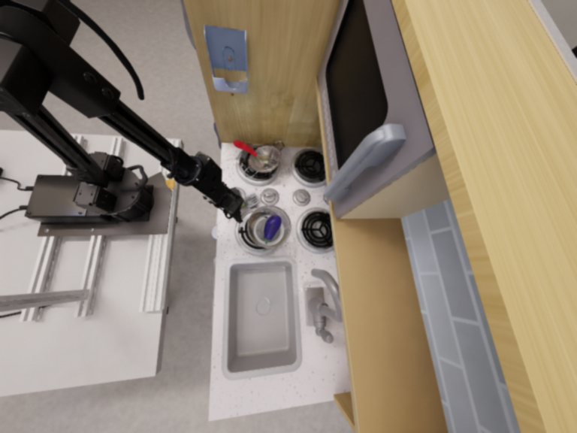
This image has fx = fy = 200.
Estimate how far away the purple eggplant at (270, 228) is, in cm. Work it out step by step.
Actual span ~ 7.4 cm
Edges: (264, 241), (277, 215)
Span in the image = sqrt((277 - 264)**2 + (241 - 215)**2) = 29 px
Distance from the camera = focal length * actual span / span in the image = 200 * 7.4 / 29 = 51.0 cm
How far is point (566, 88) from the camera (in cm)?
17.2
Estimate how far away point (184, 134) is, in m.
1.26
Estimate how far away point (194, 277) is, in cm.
103.7
